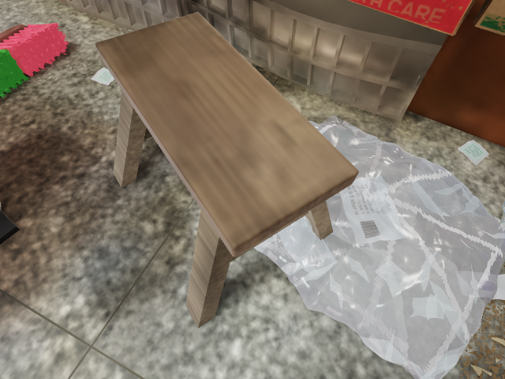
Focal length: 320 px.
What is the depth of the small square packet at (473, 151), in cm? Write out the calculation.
True size: about 4.0 cm
Endpoints: (465, 143), (481, 159)
Size in the image = sqrt((481 - 465)^2 + (159 - 143)^2) = 23 px
Depth = focal length * true size / size in the image = 320 * 4.0 / 23 = 55.7 cm
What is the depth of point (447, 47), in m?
0.512
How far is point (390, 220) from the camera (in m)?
0.451
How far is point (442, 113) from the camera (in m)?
0.598
